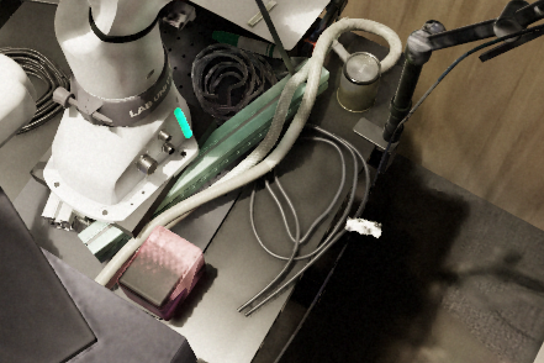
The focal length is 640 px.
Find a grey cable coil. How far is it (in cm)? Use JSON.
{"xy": [353, 225], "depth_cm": 87.8}
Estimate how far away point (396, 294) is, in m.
1.763
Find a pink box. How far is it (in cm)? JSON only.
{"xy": [158, 259], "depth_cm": 81.2}
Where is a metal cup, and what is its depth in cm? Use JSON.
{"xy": [352, 80], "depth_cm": 91.1}
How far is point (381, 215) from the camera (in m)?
1.841
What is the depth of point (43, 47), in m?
1.020
